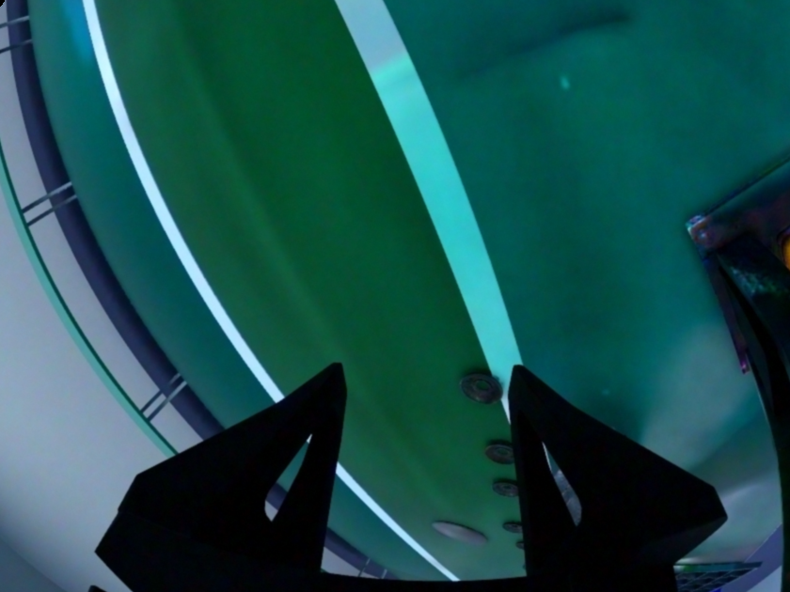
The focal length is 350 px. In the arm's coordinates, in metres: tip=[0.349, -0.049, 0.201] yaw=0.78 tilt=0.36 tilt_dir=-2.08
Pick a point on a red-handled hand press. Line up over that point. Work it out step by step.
Red-handled hand press: pixel (768, 264)
Going straight down, the gripper lands at: (506, 220)
Offset right in the image ≈ 0.155 m
Offset up in the image ≈ 0.031 m (measured parallel to the ground, though from here the point appears below the landing spot)
Image right, in the arm's axes = (cos(yaw), sin(yaw)) = (cos(0.78), sin(0.78)) = (0.711, 0.703)
Image up, in the arm's axes = (-sin(yaw), cos(yaw)) = (-0.703, 0.711)
Move = offset right × image right + offset up × image up = 0.155 × (0.711, 0.703) + 0.031 × (-0.703, 0.711) = (0.088, 0.131) m
Target = tip + move = (0.349, -0.049) + (0.088, 0.131) = (0.437, 0.082) m
Distance to move = √(0.088² + 0.131²) = 0.158 m
Lined up before moving (within 0.02 m)? 0.158 ≥ 0.02, so no
